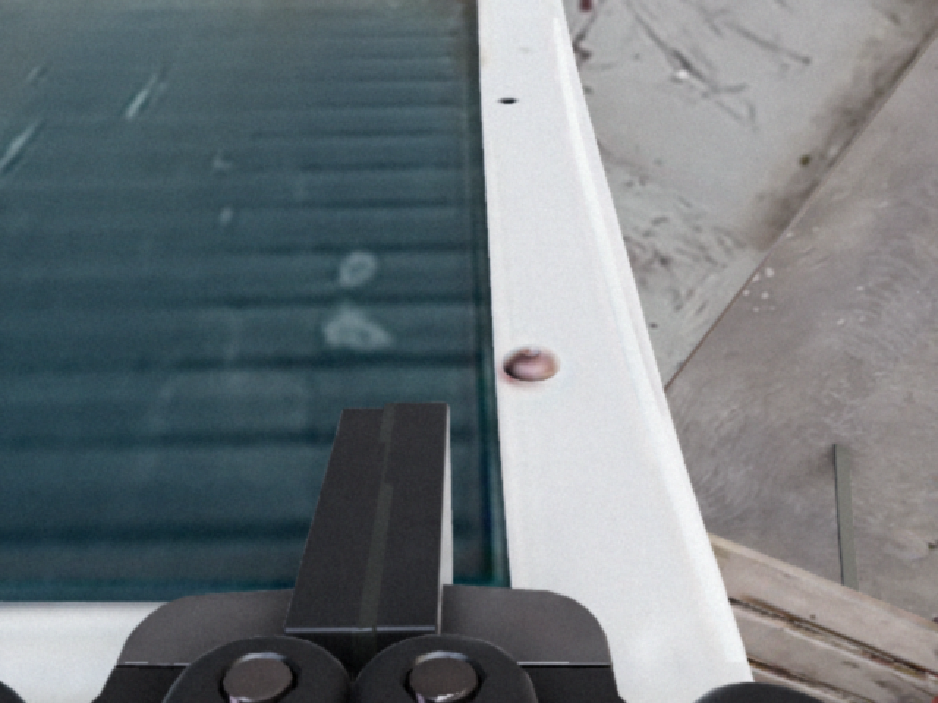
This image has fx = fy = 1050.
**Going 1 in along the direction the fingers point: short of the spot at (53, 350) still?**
Yes

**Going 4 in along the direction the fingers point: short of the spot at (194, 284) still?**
No

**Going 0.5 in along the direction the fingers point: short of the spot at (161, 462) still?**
Yes

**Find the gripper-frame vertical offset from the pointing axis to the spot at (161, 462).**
Down 0.4 in

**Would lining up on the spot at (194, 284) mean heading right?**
No

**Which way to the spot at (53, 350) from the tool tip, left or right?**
left

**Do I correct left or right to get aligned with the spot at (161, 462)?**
left

